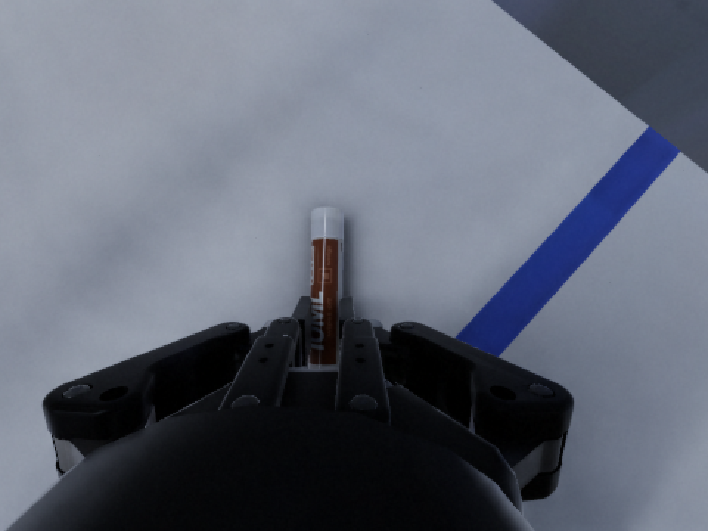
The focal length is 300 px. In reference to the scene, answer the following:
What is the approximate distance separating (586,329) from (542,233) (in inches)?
2.30

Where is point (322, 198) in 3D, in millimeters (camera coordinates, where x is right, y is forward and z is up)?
(-20, 180, 40)

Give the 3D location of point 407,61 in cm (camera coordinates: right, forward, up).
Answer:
(3.4, 19.7, 13.2)

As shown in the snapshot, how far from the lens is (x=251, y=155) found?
18.2cm

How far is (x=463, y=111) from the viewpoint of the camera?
19.3 centimetres

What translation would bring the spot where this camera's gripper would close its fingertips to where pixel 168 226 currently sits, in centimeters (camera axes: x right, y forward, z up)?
(-9.4, 0.6, 5.0)

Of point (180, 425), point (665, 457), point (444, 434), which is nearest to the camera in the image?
point (180, 425)

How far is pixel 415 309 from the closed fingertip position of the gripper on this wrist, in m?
0.050

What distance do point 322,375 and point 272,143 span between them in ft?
0.492

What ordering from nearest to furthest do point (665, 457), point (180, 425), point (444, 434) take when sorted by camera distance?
point (180, 425), point (444, 434), point (665, 457)

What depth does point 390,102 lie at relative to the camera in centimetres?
19.2

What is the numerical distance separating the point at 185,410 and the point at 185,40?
0.751ft

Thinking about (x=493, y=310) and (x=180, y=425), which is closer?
(x=180, y=425)

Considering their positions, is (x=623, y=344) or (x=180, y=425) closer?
(x=180, y=425)

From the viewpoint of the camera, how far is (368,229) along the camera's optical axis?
0.178 meters

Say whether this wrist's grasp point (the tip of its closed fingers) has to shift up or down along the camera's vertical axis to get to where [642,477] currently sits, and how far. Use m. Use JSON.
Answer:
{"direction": "down", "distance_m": 0.083}

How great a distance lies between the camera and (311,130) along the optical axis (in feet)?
0.611

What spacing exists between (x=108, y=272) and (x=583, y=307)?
0.890 feet

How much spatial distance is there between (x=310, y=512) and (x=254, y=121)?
0.670 ft

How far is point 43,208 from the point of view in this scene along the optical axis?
17.0 cm

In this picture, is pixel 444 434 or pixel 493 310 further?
pixel 493 310

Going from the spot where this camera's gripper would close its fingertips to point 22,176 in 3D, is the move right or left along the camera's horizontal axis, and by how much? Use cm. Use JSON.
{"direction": "left", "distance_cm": 18.4}

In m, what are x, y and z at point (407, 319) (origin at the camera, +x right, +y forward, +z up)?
(0.029, 0.172, -0.030)

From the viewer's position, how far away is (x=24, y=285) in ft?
0.535

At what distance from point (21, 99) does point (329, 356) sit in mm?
249

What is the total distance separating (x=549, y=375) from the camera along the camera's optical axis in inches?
6.74

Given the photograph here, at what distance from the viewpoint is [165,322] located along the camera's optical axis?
0.164 m
